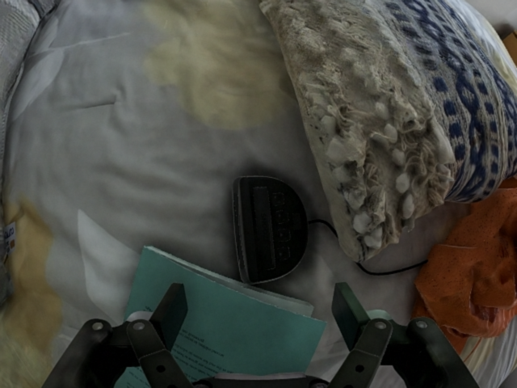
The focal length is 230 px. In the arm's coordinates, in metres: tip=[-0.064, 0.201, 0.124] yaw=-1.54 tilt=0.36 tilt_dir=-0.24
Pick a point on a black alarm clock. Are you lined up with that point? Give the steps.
Black alarm clock: pixel (262, 247)
Where the gripper would land: (253, 274)
Gap right in the image ≈ 0.008 m
Gap up in the image ≈ 0.023 m
Image right, in the arm's axes = (cos(yaw), sin(yaw)) = (cos(-1.54), sin(-1.54)) = (0.031, -1.000)
Image up, in the arm's axes = (-sin(yaw), cos(yaw)) = (1.000, 0.031)
Move = gap right × image right + gap up × image up = 0.008 × (0.031, -1.000) + 0.023 × (1.000, 0.031) = (0.023, -0.007) m
New position = tip + move = (-0.064, 0.201) + (0.023, -0.007) = (-0.041, 0.194) m
Length of the move = √(0.023² + (-0.007)²) = 0.024 m
Lined up (within 0.02 m)? 0.024 ≥ 0.02, so no
